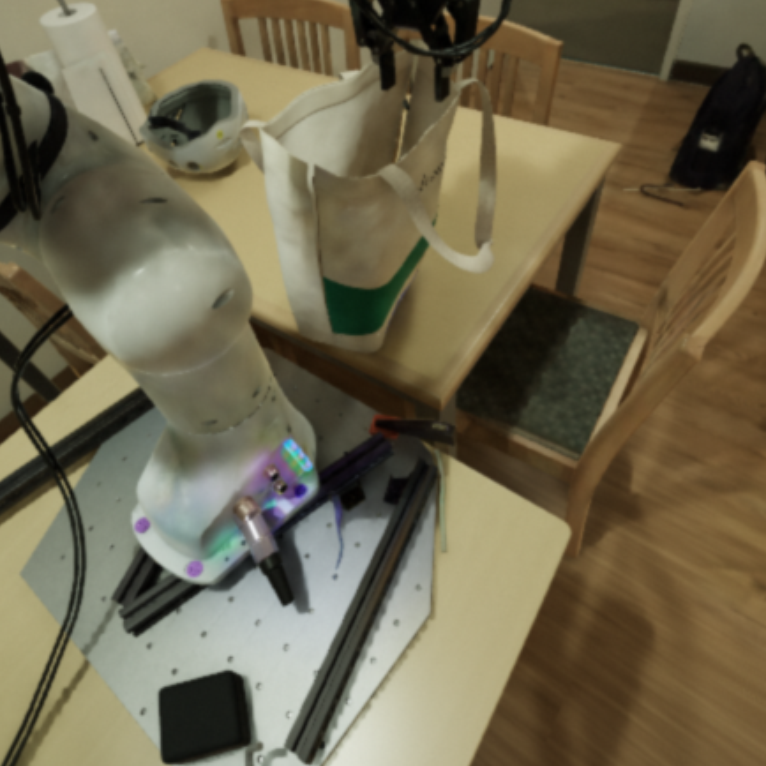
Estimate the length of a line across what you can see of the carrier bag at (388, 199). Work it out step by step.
Actual span ≈ 31.6 cm
Opposite edges: (275, 233), (495, 169)
Apparent span = sqrt((495 - 275)^2 + (233 - 169)^2) = 229 px
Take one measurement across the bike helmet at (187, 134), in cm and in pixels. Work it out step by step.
Actual span ≈ 22.3 cm
Opposite edges: (151, 152), (245, 106)
Apparent span = sqrt((245 - 151)^2 + (152 - 106)^2) = 105 px
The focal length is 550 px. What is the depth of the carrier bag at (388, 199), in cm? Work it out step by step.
Distance from the camera = focal length * actual span / apparent span = 550 * 31.6 / 229 = 75.9 cm
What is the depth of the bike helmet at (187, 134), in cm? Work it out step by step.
Distance from the camera = focal length * actual span / apparent span = 550 * 22.3 / 105 = 116.8 cm
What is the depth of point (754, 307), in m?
1.829
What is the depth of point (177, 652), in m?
0.555
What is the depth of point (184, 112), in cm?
128.2
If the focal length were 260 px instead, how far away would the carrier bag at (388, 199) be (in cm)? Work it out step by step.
Distance from the camera = focal length * actual span / apparent span = 260 * 31.6 / 229 = 35.9 cm
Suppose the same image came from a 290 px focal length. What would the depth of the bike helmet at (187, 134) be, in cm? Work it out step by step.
Distance from the camera = focal length * actual span / apparent span = 290 * 22.3 / 105 = 61.6 cm
